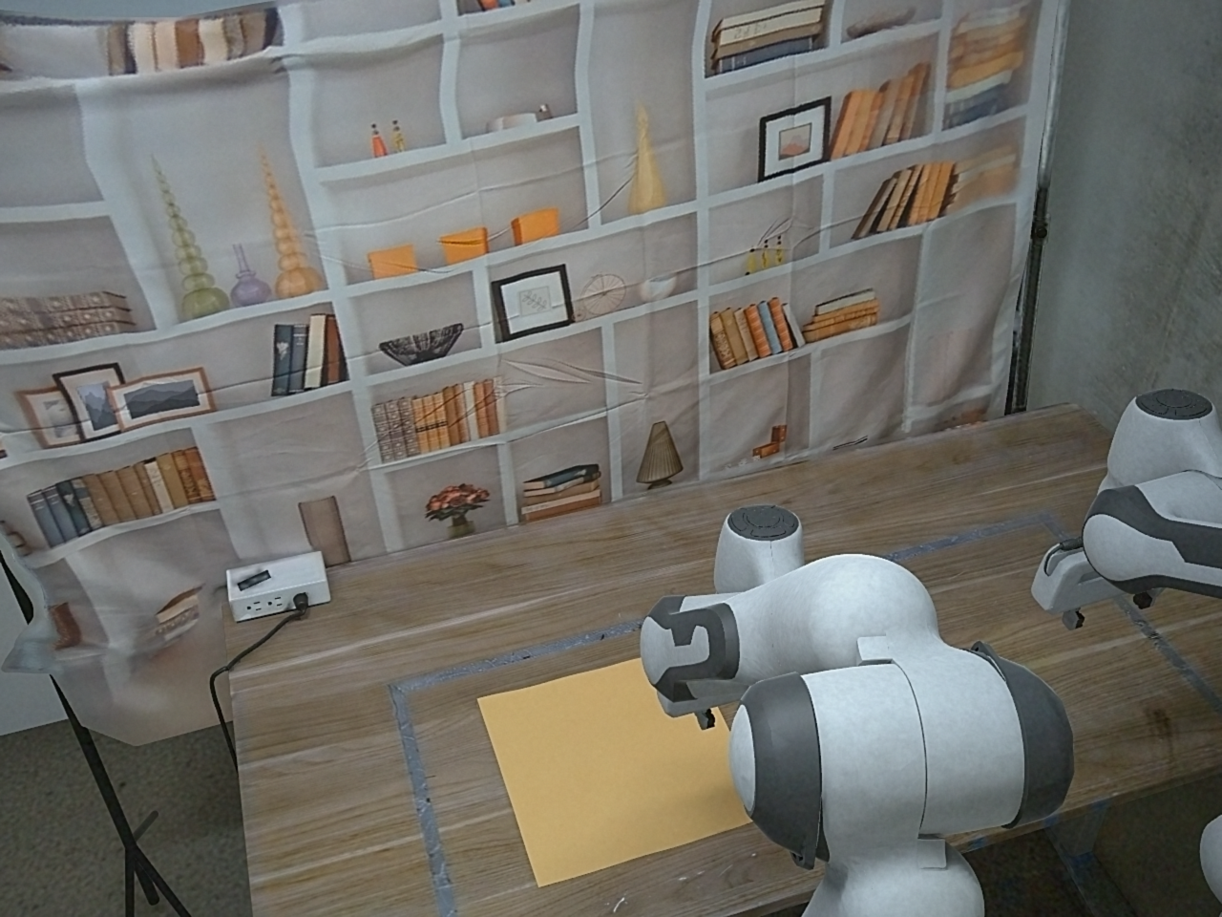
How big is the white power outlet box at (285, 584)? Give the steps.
Physical span ≈ 14.0 cm
Endpoints: (228, 597), (326, 576)
Apparent span = sqrt((326 - 228)^2 + (597 - 576)^2) = 100 px
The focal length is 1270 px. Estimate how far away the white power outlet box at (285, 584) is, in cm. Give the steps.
Distance from the camera = focal length * physical span / apparent span = 1270 * 14.0 / 100 = 177.8 cm
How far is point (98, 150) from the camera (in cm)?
142.1
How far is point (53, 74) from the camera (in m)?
1.36
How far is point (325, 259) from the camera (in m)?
1.60
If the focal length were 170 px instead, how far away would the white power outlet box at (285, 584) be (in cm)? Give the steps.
Distance from the camera = focal length * physical span / apparent span = 170 * 14.0 / 100 = 23.8 cm
